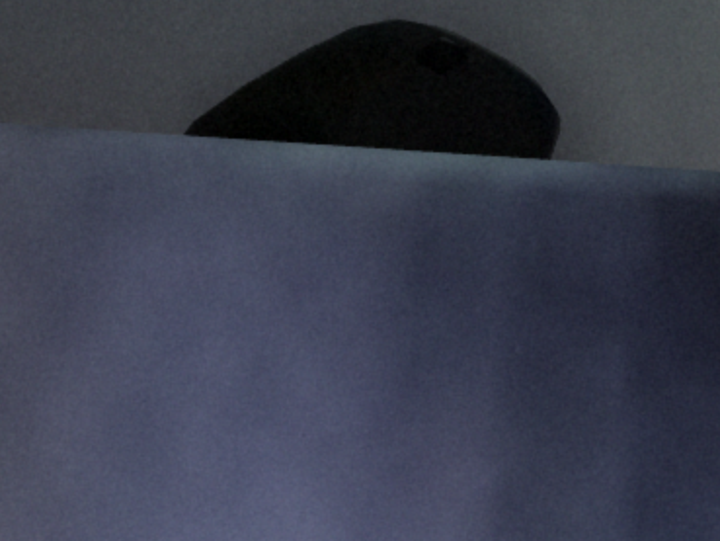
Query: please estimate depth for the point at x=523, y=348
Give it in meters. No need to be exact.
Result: 0.13 m
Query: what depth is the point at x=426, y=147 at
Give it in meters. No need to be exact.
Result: 0.29 m
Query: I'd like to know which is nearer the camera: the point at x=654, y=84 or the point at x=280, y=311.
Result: The point at x=280, y=311
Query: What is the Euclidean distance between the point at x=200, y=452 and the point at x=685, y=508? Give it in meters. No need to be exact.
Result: 0.04 m
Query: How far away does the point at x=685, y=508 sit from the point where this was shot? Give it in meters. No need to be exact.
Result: 0.12 m
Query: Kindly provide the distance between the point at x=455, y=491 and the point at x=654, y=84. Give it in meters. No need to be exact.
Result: 0.24 m
